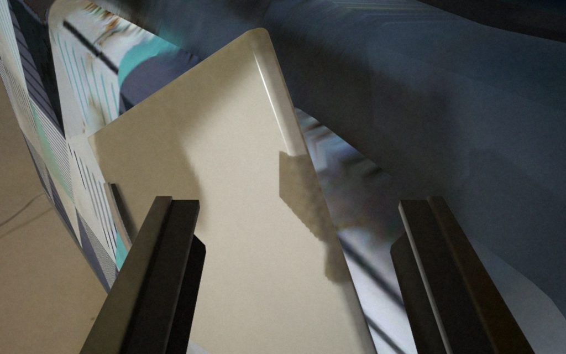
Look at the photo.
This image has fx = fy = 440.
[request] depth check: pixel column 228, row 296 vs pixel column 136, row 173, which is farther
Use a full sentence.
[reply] Of the two, pixel column 228, row 296 and pixel column 136, row 173, the farther is pixel column 136, row 173.
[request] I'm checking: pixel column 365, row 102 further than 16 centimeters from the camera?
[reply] yep
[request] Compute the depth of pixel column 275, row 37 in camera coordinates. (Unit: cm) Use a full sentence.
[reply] From the viewpoint of this photo, pixel column 275, row 37 is 25.8 centimeters away.
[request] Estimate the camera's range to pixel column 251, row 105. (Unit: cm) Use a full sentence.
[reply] The camera is separated from pixel column 251, row 105 by 17.0 centimeters.
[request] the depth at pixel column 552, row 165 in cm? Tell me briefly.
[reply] The camera depth at pixel column 552, row 165 is 15.2 centimeters.
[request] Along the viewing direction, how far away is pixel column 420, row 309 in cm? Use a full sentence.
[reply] From the lens, pixel column 420, row 309 is about 10.9 centimeters away.
